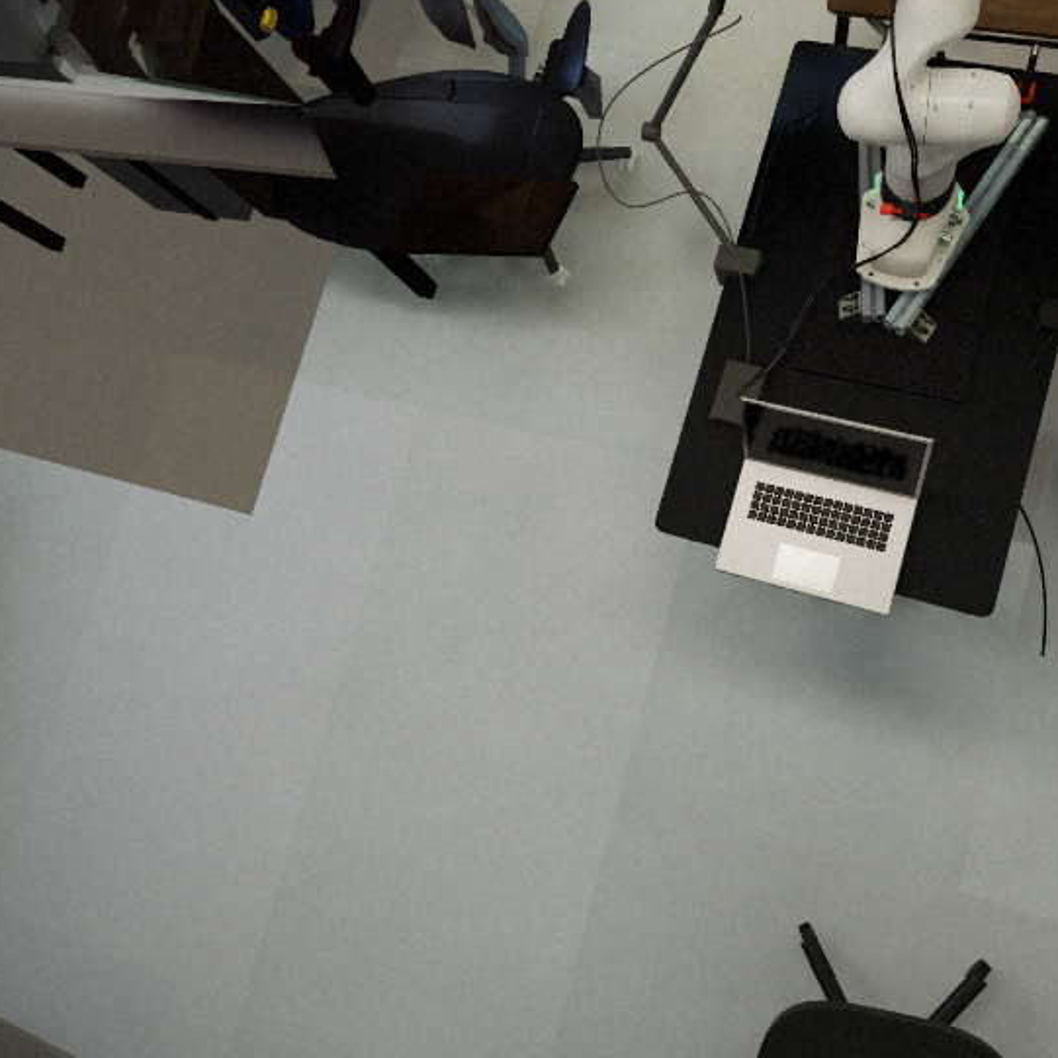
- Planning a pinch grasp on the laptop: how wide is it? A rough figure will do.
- 0.3 metres
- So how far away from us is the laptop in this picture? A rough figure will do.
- 1.9 metres
